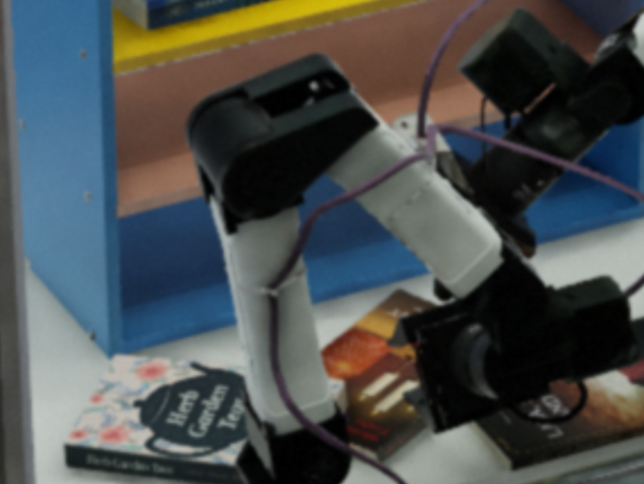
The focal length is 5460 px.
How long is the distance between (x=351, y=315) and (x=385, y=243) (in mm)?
101

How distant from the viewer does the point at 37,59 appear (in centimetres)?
452.1

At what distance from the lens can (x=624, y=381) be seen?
4.47 m

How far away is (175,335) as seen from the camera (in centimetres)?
455.1

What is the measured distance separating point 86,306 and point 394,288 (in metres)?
0.27

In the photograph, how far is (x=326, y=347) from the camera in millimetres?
4504

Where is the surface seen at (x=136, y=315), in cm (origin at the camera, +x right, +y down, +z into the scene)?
(-15.5, 6.1, 456.6)

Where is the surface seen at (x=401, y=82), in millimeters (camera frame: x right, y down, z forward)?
(67, -135, 4632)

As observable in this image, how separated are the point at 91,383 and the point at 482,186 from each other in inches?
14.43

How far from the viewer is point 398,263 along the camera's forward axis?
463.2 cm

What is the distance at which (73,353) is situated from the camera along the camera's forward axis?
4.54 metres

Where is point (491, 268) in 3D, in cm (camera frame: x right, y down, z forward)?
(12.8, 2.0, 411.5)

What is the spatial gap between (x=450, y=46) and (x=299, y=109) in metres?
0.70

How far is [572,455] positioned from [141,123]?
48.0 centimetres

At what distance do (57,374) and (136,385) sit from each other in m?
0.10

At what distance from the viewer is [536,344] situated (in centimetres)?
415.5

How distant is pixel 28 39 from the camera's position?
4529 mm

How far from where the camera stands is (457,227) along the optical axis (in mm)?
4096
